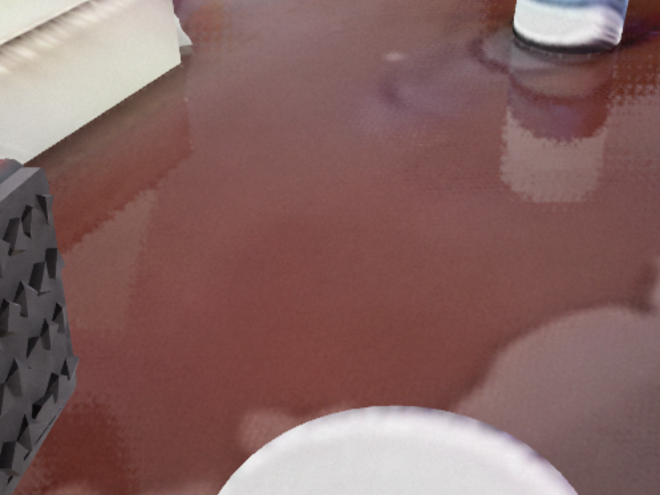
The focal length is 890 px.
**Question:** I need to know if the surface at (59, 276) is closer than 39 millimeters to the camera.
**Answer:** no

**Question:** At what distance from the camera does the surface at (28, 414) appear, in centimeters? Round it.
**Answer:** It's 8 centimeters away.

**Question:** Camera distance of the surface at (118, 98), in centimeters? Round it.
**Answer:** Maybe 34 centimeters.

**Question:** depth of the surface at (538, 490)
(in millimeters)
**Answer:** The camera is 92 millimeters from the surface at (538, 490).

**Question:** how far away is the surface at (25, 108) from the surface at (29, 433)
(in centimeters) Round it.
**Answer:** 24 centimeters

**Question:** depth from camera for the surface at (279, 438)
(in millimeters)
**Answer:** 95 millimeters or so.

